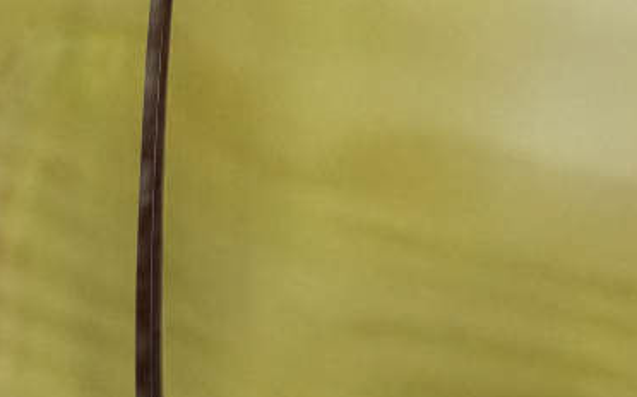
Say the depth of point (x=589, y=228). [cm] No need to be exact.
19
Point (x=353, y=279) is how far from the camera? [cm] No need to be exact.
19
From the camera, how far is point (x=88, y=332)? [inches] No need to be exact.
8
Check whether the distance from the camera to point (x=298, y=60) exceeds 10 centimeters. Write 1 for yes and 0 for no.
1
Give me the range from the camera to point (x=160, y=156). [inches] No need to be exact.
6
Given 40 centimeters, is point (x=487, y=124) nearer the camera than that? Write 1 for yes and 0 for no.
1
